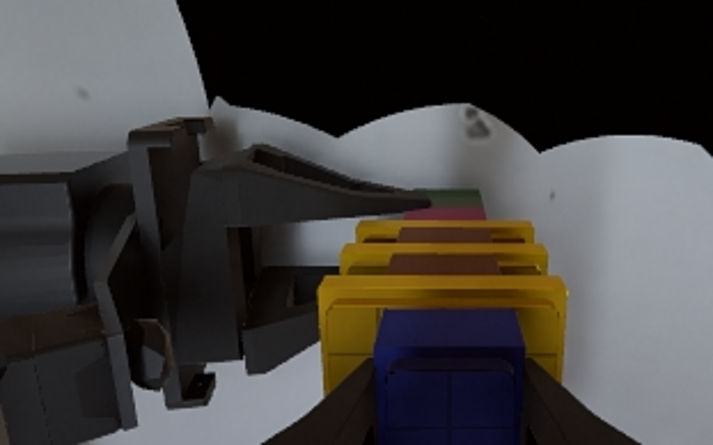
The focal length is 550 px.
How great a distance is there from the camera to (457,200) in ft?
0.762

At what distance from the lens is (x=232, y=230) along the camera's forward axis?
0.205 m

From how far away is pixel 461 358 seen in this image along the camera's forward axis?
11.2 cm

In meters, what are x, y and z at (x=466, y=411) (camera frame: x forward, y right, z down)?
(0.110, 0.024, 0.039)

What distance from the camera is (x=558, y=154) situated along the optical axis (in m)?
0.243

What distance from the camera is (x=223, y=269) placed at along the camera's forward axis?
0.654ft

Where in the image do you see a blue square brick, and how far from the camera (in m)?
[455,388], 0.109 m

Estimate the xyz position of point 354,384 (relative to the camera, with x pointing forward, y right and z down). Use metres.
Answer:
(0.105, 0.001, 0.030)

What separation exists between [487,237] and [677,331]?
0.150m

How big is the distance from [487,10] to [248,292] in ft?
0.748

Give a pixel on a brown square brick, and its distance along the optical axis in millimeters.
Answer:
[471, 264], 154 millimeters

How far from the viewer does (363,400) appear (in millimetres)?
101

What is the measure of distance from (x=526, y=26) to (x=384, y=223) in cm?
18.4

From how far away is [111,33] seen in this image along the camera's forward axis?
0.265 meters

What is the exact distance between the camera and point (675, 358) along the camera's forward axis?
259 millimetres
